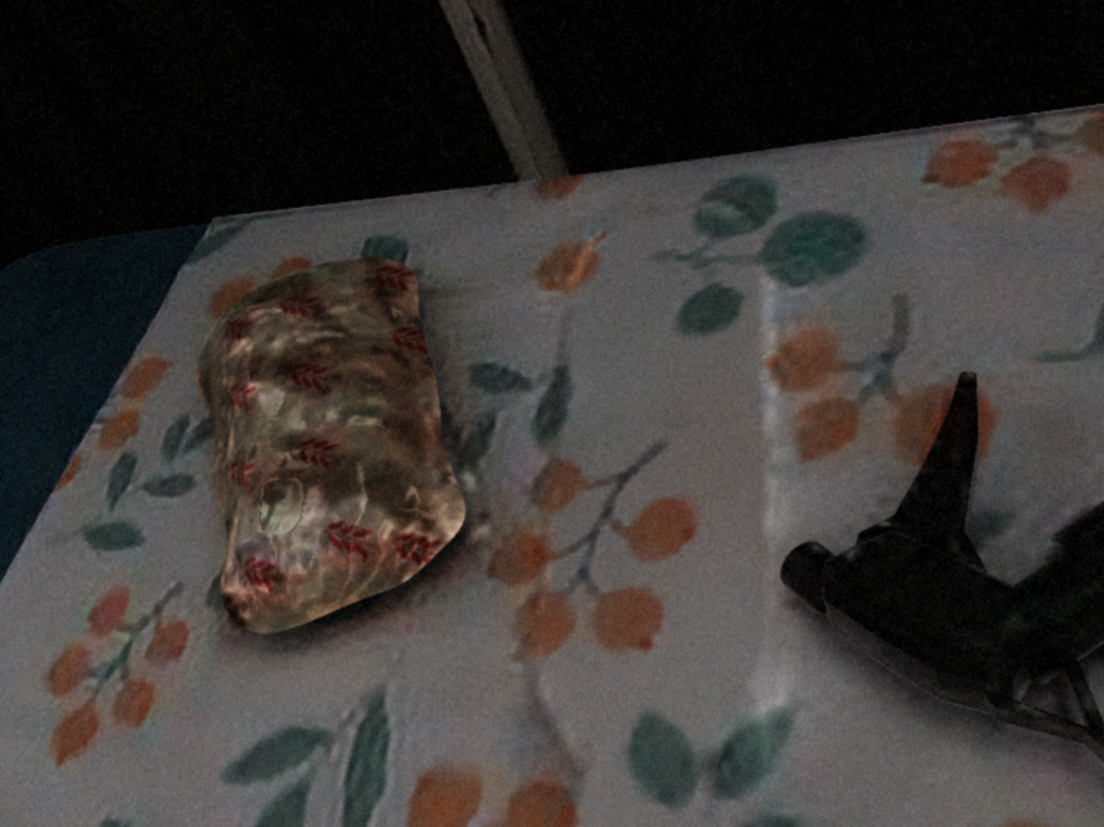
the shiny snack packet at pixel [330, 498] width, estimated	8.5cm
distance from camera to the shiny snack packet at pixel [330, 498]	35.2cm
